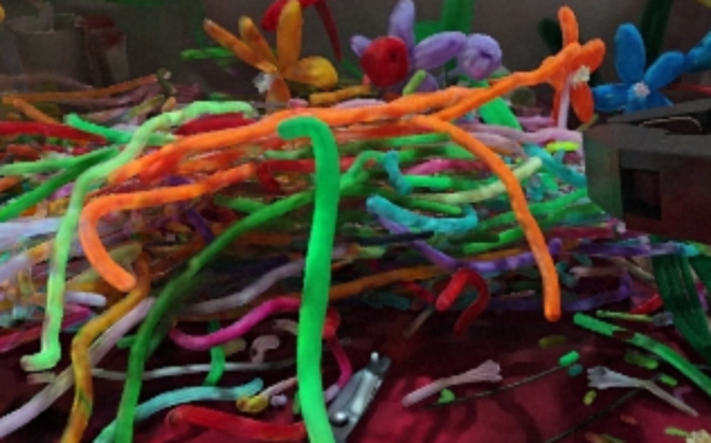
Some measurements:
From the lens, the dark green leaf near (698, 331) is about three hundred twenty-six millimetres away.
From the lens, pixel (163, 221) is about three hundred twenty-three millimetres away.
From the lens, pixel (226, 154) is about three hundred six millimetres away.
From the lens, pixel (129, 172) is about two hundred eighty-six millimetres away.
